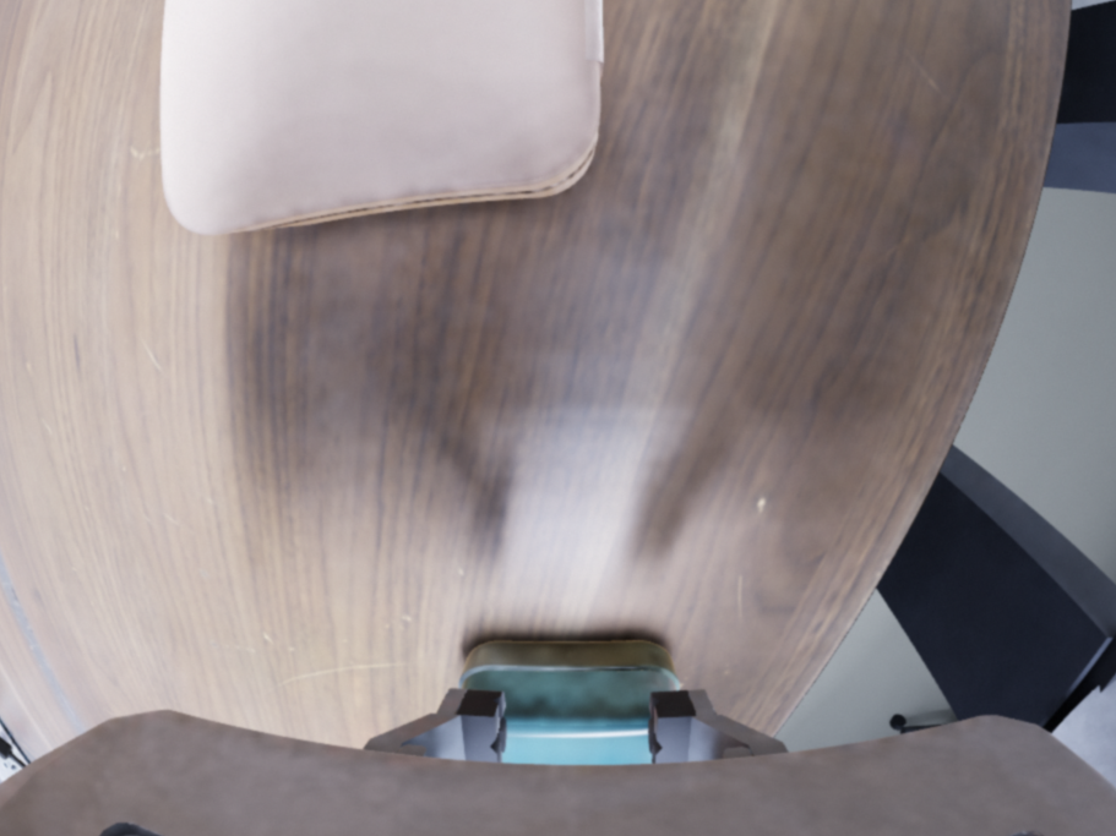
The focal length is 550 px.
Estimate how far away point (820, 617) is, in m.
0.199
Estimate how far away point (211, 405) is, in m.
0.157
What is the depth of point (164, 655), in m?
0.216
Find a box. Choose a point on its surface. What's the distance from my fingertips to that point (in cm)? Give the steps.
Where the fingertips would meet: pixel (577, 712), depth ≈ 14.0 cm
Box: pixel (517, 651), depth ≈ 19.2 cm
Forward = object depth − fingertip depth = 19.2 − 14.0 = 5.2 cm
Right of the fingertips ≈ -2.3 cm
Down from the fingertips ≈ -0.1 cm
Distance = √(forward² + right² + down²) = √(5.2² + (-2.3)² + (-0.1)²) = 5.7 cm
